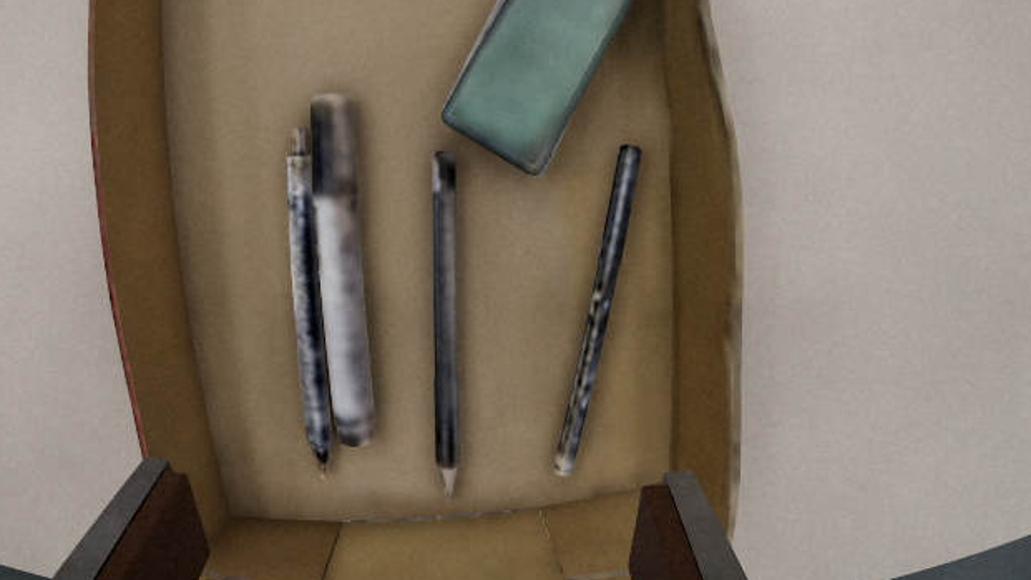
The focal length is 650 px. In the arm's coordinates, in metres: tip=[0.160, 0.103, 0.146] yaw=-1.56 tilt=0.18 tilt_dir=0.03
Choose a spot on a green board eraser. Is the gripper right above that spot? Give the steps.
Green board eraser: pixel (520, 77)
Going straight down, the gripper lands at: (463, 261)
Error right in the image: about 0.023 m
Error up in the image: about 0.073 m
Image right, in the arm's axes = (cos(yaw), sin(yaw)) = (cos(-1.56), sin(-1.56)) = (0.011, -1.000)
Image up, in the arm's axes = (-sin(yaw), cos(yaw)) = (1.000, 0.011)
Move = error right * image right + error up * image up = 0.023 * (0.011, -1.000) + 0.073 * (1.000, 0.011) = (0.073, -0.022) m
New position = tip + move = (0.160, 0.103) + (0.073, -0.022) = (0.233, 0.081) m
Distance to move = sqrt(0.073^2 + (-0.022)^2) = 0.076 m
Lined up (within 0.02 m)? 0.076 >= 0.02, so no
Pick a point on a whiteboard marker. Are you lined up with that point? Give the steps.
Whiteboard marker: pixel (344, 263)
Going straight down, the gripper lands at: (463, 261)
Error right in the image: about -0.047 m
Error up in the image: about 0.002 m
Image right, in the arm's axes = (cos(yaw), sin(yaw)) = (cos(-1.56), sin(-1.56)) = (0.011, -1.000)
Image up, in the arm's axes = (-sin(yaw), cos(yaw)) = (1.000, 0.011)
Move = error right * image right + error up * image up = -0.047 * (0.011, -1.000) + 0.002 * (1.000, 0.011) = (0.001, 0.047) m
New position = tip + move = (0.160, 0.103) + (0.001, 0.047) = (0.161, 0.150) m
Distance to move = sqrt(0.001^2 + 0.047^2) = 0.047 m
Lined up (within 0.02 m)? 0.047 >= 0.02, so no
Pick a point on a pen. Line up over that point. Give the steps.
Pen: pixel (312, 374)
Going straight down, the gripper lands at: (463, 261)
Error right in the image: about -0.065 m
Error up in the image: about -0.048 m
Image right, in the arm's axes = (cos(yaw), sin(yaw)) = (cos(-1.56), sin(-1.56)) = (0.011, -1.000)
Image up, in the arm's axes = (-sin(yaw), cos(yaw)) = (1.000, 0.011)
Move = error right * image right + error up * image up = -0.065 * (0.011, -1.000) + (-0.048) * (1.000, 0.011) = (-0.049, 0.064) m
New position = tip + move = (0.160, 0.103) + (-0.049, 0.064) = (0.111, 0.167) m
Distance to move = sqrt((-0.049)^2 + 0.064^2) = 0.081 m
Lined up before the move (within 0.02 m)? 0.081 >= 0.02, so no
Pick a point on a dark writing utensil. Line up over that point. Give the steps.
Dark writing utensil: pixel (447, 384)
Going straight down, the gripper lands at: (463, 261)
Error right in the image: about -0.007 m
Error up in the image: about -0.052 m
Image right, in the arm's axes = (cos(yaw), sin(yaw)) = (cos(-1.56), sin(-1.56)) = (0.011, -1.000)
Image up, in the arm's axes = (-sin(yaw), cos(yaw)) = (1.000, 0.011)
Move = error right * image right + error up * image up = -0.007 * (0.011, -1.000) + (-0.052) * (1.000, 0.011) = (-0.052, 0.006) m
New position = tip + move = (0.160, 0.103) + (-0.052, 0.006) = (0.108, 0.109) m
Distance to move = sqrt((-0.052)^2 + 0.006^2) = 0.052 m
Lined up before the move (within 0.02 m)? 0.052 >= 0.02, so no
